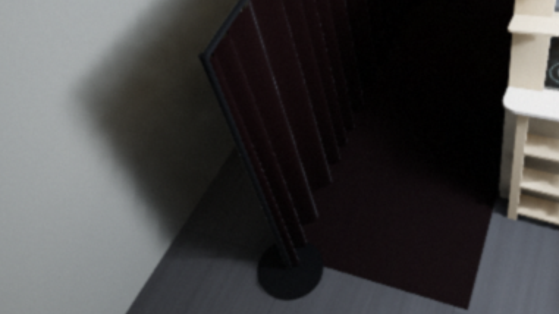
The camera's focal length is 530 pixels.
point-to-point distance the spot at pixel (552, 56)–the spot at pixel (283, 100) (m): 0.88
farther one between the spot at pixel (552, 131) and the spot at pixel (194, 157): spot at pixel (194, 157)
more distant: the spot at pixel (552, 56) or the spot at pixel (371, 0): spot at pixel (371, 0)
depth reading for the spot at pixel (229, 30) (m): 1.48
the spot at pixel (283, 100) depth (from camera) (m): 1.90
